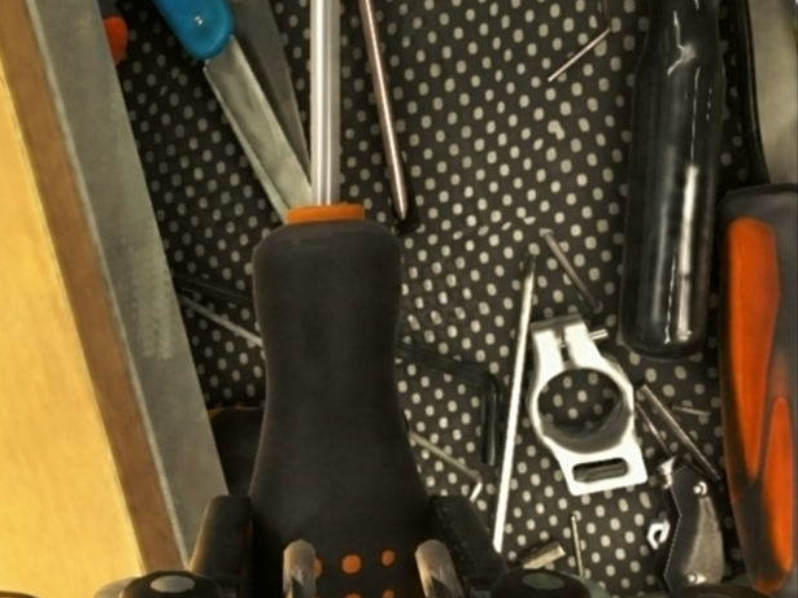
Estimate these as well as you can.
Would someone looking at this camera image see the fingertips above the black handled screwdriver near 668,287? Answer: No.
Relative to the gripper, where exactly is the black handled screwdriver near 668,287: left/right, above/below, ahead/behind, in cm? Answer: Head 9.3 centimetres to the right, 2.8 centimetres up and 12.0 centimetres forward.
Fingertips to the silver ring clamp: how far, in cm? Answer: It's 15.9 centimetres.
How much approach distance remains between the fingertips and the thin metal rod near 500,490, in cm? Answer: Looks like 14.8 centimetres.
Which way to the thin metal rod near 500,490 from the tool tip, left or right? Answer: Right, that's it.
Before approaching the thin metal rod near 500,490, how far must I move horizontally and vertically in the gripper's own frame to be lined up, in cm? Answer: The in-plane displacement from the gripper axis to the thin metal rod near 500,490 amounts to 5.6 centimetres to the right and 3.9 centimetres down.
